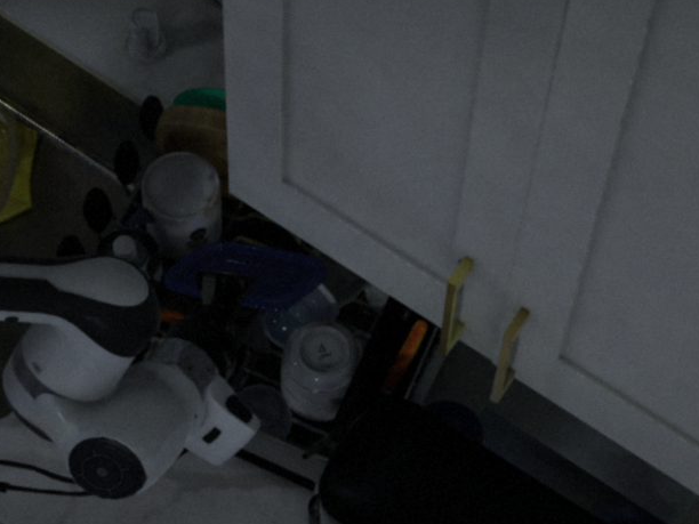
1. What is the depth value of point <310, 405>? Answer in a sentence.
The camera is separated from point <310, 405> by 2.61 metres.
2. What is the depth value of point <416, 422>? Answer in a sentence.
The camera is separated from point <416, 422> by 2.44 metres.
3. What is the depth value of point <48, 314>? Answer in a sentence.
The camera is separated from point <48, 314> by 2.24 metres.
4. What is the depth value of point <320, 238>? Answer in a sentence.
The camera is separated from point <320, 238> by 2.36 metres.
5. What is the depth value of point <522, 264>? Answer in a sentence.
The camera is separated from point <522, 264> by 2.14 metres.
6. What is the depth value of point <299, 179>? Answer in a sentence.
The camera is separated from point <299, 179> by 2.31 metres.
